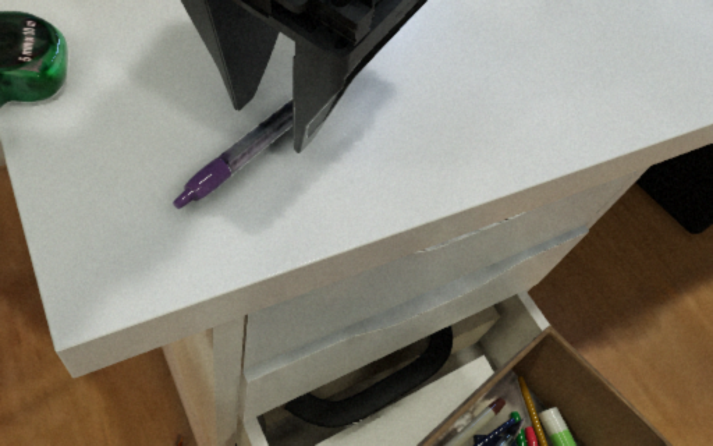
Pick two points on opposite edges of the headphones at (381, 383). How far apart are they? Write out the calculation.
True size ≈ 16.6 cm
Edge pixels: (303, 420), (451, 351)
Size in pixels = √((451 - 303)² + (420 - 351)²) = 163 px
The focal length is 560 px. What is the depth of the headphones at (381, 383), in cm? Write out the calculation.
Distance = focal length × true size / size in pixels = 560 × 16.6 / 163 = 57.0 cm
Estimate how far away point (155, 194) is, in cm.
25.2
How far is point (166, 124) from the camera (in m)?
0.275
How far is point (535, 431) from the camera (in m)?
0.501
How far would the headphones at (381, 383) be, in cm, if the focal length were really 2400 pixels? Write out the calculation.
Distance = focal length × true size / size in pixels = 2400 × 16.6 / 163 = 244.4 cm
